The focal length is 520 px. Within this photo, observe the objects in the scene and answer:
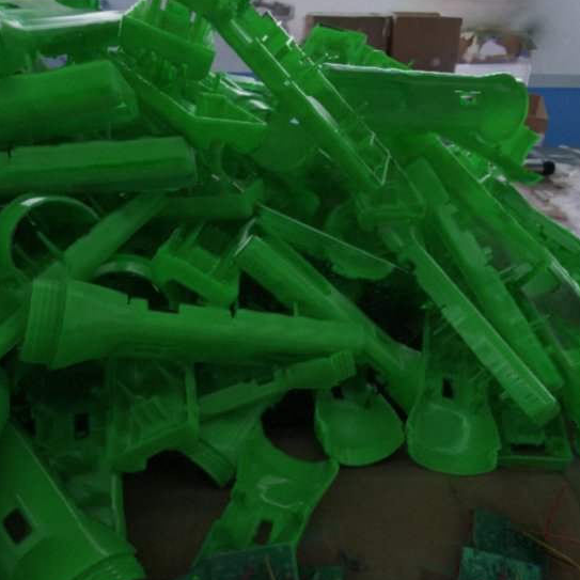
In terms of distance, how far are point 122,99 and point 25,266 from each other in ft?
0.411

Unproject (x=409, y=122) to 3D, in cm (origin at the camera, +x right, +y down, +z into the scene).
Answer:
(8.4, -11.7, 36.4)

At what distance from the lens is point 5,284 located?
23.3 cm

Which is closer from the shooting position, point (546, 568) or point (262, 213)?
point (546, 568)

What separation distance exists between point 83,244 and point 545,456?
264 mm

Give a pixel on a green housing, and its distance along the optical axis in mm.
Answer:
(79, 308), 205 mm

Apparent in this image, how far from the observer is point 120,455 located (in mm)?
231

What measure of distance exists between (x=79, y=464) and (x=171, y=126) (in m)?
0.167

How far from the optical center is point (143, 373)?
297 millimetres

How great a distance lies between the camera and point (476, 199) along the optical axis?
0.355 meters

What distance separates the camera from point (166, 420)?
244 millimetres

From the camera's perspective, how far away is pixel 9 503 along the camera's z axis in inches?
8.68

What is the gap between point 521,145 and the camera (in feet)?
1.385

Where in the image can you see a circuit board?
[494, 541]

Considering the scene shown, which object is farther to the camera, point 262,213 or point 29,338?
point 262,213

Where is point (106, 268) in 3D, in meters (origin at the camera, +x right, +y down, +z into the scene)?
(-0.089, -0.010, 0.256)

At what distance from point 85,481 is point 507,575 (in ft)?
0.664

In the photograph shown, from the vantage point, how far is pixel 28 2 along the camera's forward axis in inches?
10.56

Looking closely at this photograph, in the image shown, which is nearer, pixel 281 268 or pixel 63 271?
pixel 63 271
